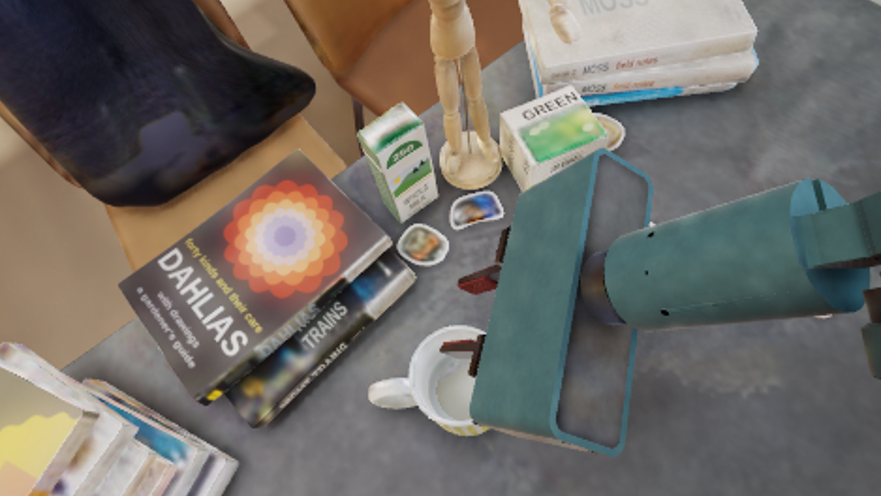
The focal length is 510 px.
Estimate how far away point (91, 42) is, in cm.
77.9
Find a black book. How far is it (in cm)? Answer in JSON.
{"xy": [277, 387], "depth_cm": 47.9}
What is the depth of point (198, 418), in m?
0.504
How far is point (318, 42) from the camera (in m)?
0.962
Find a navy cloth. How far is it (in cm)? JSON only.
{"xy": [47, 40], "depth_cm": 74.6}
